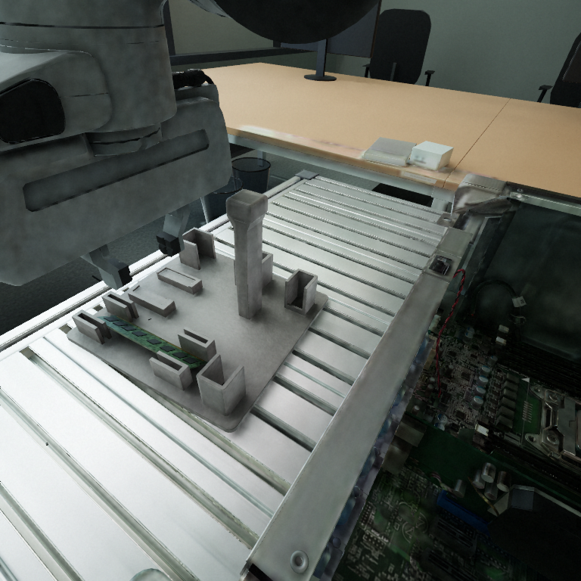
Tell which is farther away: the grey parts holder tray at 194,295 or the small box at 420,153. -> The small box.
What is the distance between the camera and the spot at pixel 11,50? Give it in meters. -> 0.165 metres.
How far does the green memory module at 147,342 sit from the flat grey box at 396,154? Give it in meters. -> 0.892 metres.
Calculate the distance from the spot at pixel 422,213 to the small box at 420,153. Give it in meters. -> 0.395 metres.
Could you tell me how far apart the spot at pixel 460,478 and the grey parts holder tray at 194,295 really are? Give it in meters. -> 0.322 metres.
Which object lies further away from the lens, the spot at pixel 307,508 or the green memory module at 147,342? -> The green memory module at 147,342.
Pick the nearer of the flat grey box at 396,154 and the spot at pixel 460,478. -> The spot at pixel 460,478.
Can you tell me whether the spot at pixel 422,213 or the spot at pixel 518,548 is closer to the camera? -> The spot at pixel 518,548.
